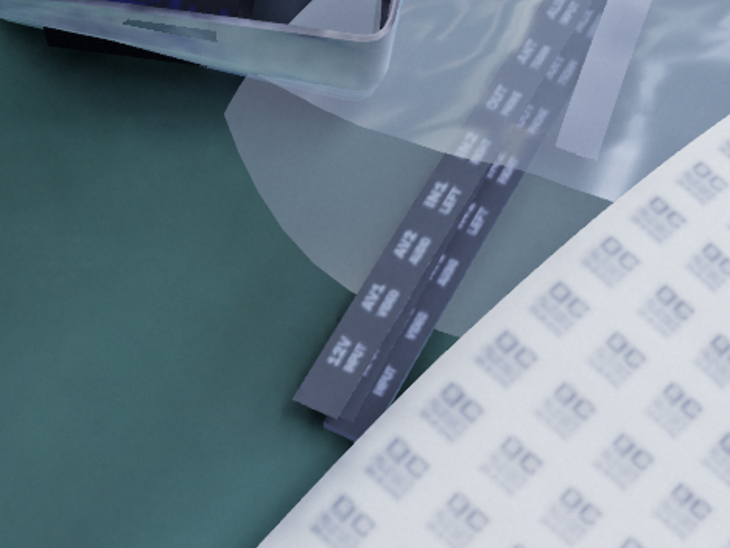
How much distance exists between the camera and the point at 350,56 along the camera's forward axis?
370 millimetres

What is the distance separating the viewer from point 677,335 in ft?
1.14

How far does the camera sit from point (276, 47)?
0.38 m

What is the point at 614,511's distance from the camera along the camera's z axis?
337 millimetres

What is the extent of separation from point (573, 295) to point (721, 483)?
0.183 ft

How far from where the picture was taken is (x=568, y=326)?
34.4cm

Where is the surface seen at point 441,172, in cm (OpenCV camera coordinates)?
(2.1, -2.7, 39.9)

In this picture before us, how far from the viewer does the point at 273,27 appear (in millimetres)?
363

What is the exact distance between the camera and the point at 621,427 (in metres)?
0.34

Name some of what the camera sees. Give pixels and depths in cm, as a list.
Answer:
- dark grey label strip (447, 179): 39.8 cm

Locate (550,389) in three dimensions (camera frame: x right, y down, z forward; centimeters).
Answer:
(4.3, 2.7, 34.1)

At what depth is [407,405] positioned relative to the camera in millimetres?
336
